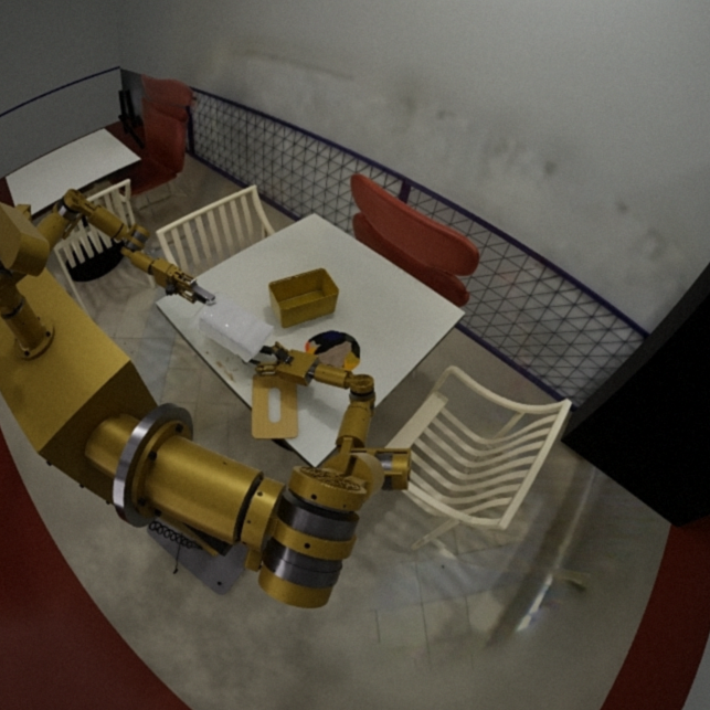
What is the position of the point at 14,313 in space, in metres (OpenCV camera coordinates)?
(-0.452, -0.047, 0.372)

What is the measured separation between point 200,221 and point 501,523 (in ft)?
5.114

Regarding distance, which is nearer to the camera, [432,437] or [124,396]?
[124,396]

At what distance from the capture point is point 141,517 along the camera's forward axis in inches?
16.61

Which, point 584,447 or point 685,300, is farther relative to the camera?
point 584,447

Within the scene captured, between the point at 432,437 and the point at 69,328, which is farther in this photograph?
the point at 432,437

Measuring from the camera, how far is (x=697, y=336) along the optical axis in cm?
108.8

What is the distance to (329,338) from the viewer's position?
1.234m

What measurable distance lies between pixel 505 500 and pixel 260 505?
790 millimetres

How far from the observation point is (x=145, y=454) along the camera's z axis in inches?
15.50

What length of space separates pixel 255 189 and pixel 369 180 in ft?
1.859

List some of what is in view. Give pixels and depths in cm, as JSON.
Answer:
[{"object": "plastic wrapper", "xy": [218, 315], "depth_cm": 102.5}, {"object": "yellow box", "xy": [295, 309], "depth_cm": 118.1}, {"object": "slatted chair", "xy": [425, 411], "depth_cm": 151.1}, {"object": "tissue box lid", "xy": [271, 428], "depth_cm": 103.2}]

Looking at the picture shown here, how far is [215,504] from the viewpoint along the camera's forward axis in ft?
1.305

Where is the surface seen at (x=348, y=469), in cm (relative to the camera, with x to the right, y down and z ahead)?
(-1.1, 17.2, 56.2)

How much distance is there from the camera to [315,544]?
0.389 meters

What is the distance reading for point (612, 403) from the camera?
1.567m

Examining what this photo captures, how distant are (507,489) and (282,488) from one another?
0.801m

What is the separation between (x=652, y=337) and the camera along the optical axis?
55.24 inches
